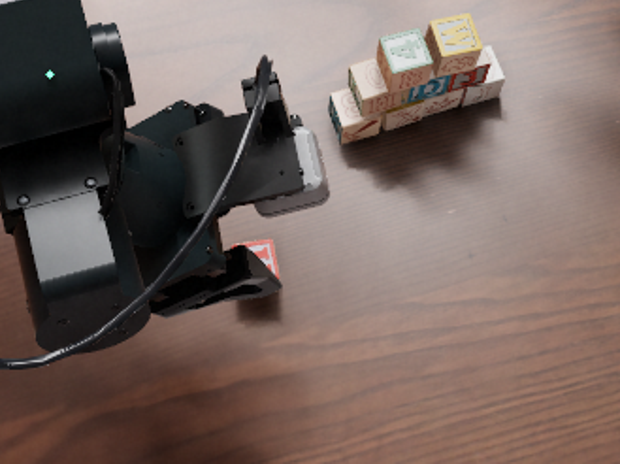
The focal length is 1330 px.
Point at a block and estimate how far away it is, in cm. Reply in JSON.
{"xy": [402, 49], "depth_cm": 90.3}
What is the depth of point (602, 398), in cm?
89.1
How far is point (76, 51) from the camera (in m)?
0.61
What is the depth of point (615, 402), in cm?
88.9
